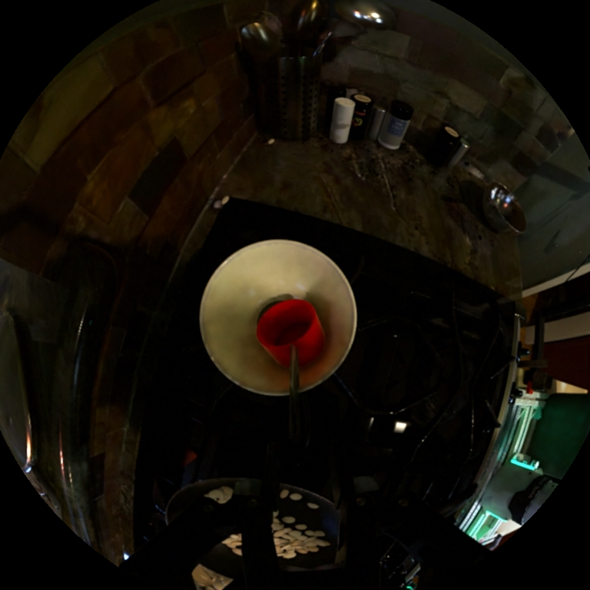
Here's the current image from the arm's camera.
1. Please tell me the depth of the spoon @ (x=262, y=49) as seen from the camera.
A: 31.1 cm B: 10.0 cm C: 17.7 cm D: 5.7 cm
C: 17.7 cm
2. Estimate the distance from the camera to the red measuring cup @ (x=283, y=343).
A: 39.5 cm B: 20.4 cm
B: 20.4 cm
3. How far away from the viewer does the stove grate @ (x=391, y=317) sit?
A: 22.2 cm B: 4.3 cm C: 7.5 cm D: 12.9 cm
A: 22.2 cm
4. How far from the camera would you say the point at (x=220, y=313) is?
A: 17.9 cm B: 39.2 cm C: 3.7 cm D: 8.2 cm
A: 17.9 cm
5. How long would a straight line from the red measuring cup @ (x=283, y=343) to the spoon @ (x=262, y=49) be?
A: 39.8 cm B: 154.2 cm C: 78.3 cm
A: 39.8 cm
6. Find the depth of the point at (x=313, y=389).
A: 25.5 cm B: 39.9 cm
A: 25.5 cm
